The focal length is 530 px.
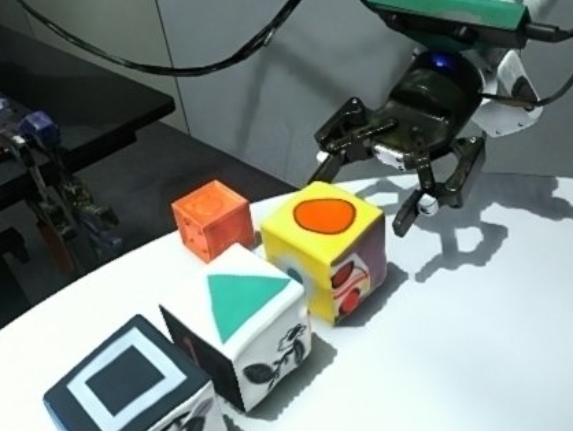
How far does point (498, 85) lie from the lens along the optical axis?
1.554 ft

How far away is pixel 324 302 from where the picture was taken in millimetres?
424

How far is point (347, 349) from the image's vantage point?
1.374ft

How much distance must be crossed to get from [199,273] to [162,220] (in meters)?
1.398

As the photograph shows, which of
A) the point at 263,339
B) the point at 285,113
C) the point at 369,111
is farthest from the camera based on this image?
the point at 285,113

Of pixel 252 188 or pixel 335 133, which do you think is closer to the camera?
pixel 335 133

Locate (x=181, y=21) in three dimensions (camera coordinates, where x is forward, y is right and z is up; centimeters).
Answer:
(176.3, -34.9, 64.6)

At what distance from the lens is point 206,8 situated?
1639 mm

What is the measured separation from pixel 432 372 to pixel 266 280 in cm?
14.4

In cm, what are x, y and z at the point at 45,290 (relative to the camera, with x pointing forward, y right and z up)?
(154.9, -69.7, -21.7)

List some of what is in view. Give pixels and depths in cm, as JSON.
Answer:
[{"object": "small red-orange cube toy", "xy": [225, 223], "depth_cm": 49.2}]

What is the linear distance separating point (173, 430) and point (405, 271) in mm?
254

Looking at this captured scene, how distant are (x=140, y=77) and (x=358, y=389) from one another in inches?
79.18

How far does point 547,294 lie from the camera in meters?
0.441

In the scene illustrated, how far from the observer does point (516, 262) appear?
472mm

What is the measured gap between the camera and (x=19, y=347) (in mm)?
454

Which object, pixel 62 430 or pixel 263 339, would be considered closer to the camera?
pixel 62 430

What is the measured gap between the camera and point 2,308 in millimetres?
714
